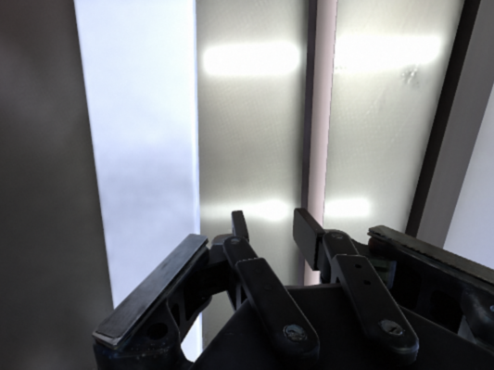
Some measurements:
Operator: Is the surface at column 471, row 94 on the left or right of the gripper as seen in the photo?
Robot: Right
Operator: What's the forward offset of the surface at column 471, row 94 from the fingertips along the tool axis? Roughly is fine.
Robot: 4 centimeters
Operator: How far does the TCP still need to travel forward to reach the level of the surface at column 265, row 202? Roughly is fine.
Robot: 6 centimeters
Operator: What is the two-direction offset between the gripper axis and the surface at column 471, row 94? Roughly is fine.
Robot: Right: 15 centimeters / up: 8 centimeters
